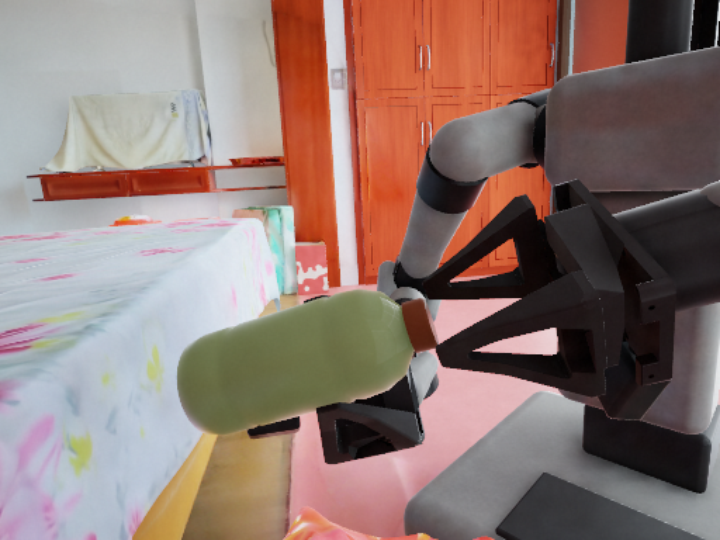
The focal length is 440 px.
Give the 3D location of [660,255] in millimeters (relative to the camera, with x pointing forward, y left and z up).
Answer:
(204, -138, 7)

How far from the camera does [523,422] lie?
79.9 centimetres

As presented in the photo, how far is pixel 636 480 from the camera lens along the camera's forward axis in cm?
63.8

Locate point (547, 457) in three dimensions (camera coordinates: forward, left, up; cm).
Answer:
(69.8, -29.5, -29.5)

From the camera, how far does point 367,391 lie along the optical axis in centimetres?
24.3

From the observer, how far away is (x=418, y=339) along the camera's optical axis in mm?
242

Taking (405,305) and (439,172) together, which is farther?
(439,172)

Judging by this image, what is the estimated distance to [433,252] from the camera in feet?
2.24

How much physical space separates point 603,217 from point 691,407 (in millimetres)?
409

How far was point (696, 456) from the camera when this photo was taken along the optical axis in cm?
59.6

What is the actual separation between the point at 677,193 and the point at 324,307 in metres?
0.43

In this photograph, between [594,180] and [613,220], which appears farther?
[594,180]

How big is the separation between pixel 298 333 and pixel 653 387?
0.676 feet

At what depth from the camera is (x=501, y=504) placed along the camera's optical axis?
1.987ft

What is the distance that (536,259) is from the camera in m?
0.27

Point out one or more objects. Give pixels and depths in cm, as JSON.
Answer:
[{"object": "olive green bottle", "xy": [259, 378], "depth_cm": 24.2}]

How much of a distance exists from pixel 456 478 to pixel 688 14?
641mm

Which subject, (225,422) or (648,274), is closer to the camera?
(648,274)
